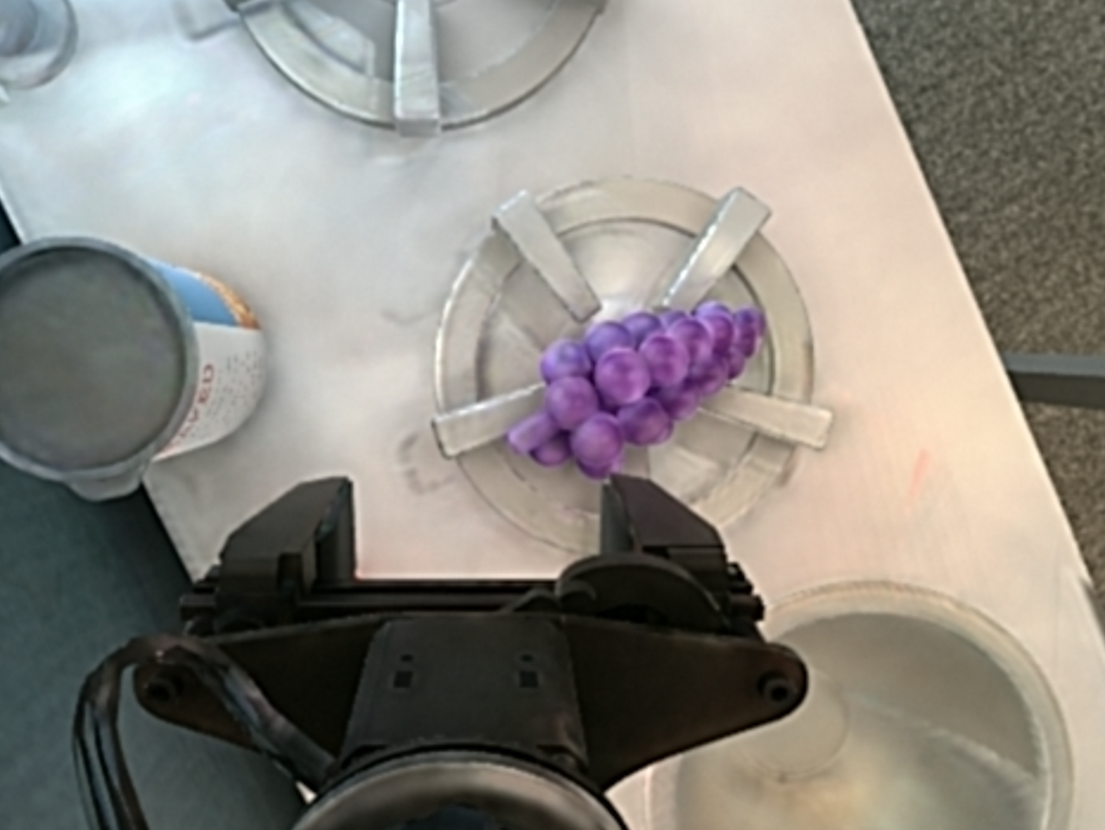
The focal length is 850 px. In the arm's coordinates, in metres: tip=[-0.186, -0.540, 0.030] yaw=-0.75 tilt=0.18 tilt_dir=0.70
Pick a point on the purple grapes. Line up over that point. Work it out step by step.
Purple grapes: at (629, 404)
Going straight down, the gripper lands at: (475, 462)
Gap right in the picture ≈ 0.047 m
Gap up in the picture ≈ 0.022 m
Picture right, in the arm's axes = (cos(yaw), sin(yaw)) = (cos(-0.75), sin(-0.75)) = (0.732, -0.682)
Picture up, in the arm's axes = (-sin(yaw), cos(yaw)) = (0.682, 0.732)
Move = gap right × picture right + gap up × picture up = 0.047 × (0.732, -0.682) + 0.022 × (0.682, 0.732) = (0.049, -0.016) m
Target = tip + move = (-0.186, -0.540) + (0.049, -0.016) = (-0.137, -0.556) m
Distance to move = √(0.049² + (-0.016)²) = 0.052 m
Already lined up (within 0.02 m)? 0.052 ≥ 0.02, so no
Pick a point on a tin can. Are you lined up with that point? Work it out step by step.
Tin can: at (160, 359)
Going straight down, the gripper lands at: (475, 462)
Gap right in the picture ≈ -0.082 m
Gap up in the picture ≈ 0.035 m
Picture right, in the arm's axes = (cos(yaw), sin(yaw)) = (cos(-0.75), sin(-0.75)) = (0.732, -0.682)
Picture up, in the arm's axes = (-sin(yaw), cos(yaw)) = (0.682, 0.732)
Move = gap right × picture right + gap up × picture up = -0.082 × (0.732, -0.682) + 0.035 × (0.682, 0.732) = (-0.036, 0.082) m
Target = tip + move = (-0.186, -0.540) + (-0.036, 0.082) = (-0.222, -0.458) m
Distance to move = √((-0.036)² + 0.082²) = 0.090 m
Lined up (within 0.02 m)? 0.090 ≥ 0.02, so no
